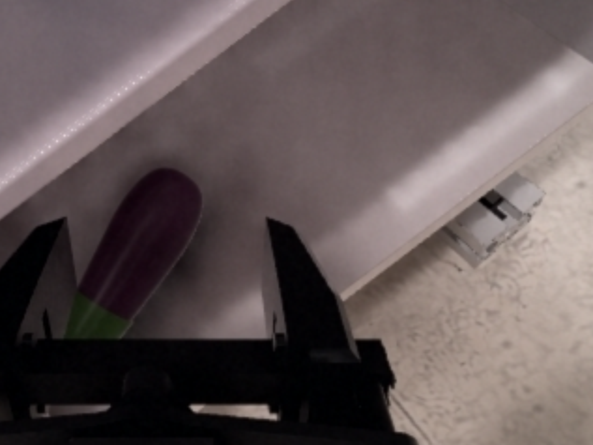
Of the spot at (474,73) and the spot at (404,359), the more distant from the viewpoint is the spot at (404,359).
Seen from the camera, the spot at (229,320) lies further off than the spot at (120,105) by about 5.4 in.
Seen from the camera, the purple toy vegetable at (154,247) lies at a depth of 7.7 in.
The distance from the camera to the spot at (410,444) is 4.4 in.
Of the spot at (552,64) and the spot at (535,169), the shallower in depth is the spot at (552,64).
